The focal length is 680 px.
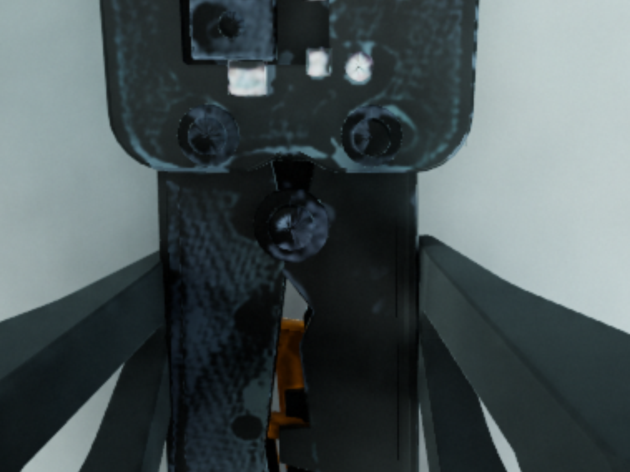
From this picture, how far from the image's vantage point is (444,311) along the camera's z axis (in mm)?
87

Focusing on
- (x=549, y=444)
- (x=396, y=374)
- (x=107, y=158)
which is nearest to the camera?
(x=549, y=444)

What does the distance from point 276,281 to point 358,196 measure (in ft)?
0.060

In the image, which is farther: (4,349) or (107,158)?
(107,158)

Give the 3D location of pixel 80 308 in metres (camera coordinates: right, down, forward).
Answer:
(-0.028, 0.009, 0.081)

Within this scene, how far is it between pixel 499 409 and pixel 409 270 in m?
0.042

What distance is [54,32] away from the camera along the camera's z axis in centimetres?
14.4

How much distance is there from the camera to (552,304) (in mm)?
72

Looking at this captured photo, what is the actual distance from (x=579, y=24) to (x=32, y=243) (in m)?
0.130

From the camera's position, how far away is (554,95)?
143 millimetres

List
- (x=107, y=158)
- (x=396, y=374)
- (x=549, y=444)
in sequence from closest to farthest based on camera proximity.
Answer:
(x=549, y=444), (x=396, y=374), (x=107, y=158)

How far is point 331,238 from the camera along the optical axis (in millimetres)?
103

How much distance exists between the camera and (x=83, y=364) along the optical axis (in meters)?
0.077

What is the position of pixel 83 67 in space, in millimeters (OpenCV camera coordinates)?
(-49, -36, 145)

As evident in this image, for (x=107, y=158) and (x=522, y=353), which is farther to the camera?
(x=107, y=158)

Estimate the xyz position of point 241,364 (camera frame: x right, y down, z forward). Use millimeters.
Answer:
(-12, 21, 109)

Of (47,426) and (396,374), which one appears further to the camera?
(396,374)

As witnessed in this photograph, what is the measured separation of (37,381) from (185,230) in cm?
4.1

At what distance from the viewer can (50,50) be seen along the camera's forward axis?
0.474 ft

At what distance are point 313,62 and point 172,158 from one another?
0.081ft

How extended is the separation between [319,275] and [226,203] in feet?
0.059

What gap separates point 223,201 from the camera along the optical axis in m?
0.102

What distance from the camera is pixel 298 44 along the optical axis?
0.095m
